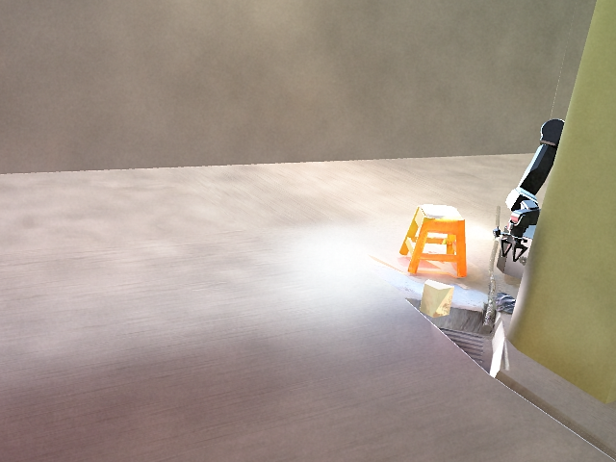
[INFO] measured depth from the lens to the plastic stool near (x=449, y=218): 336 centimetres
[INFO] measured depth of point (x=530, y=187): 327 centimetres
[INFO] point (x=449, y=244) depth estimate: 360 centimetres
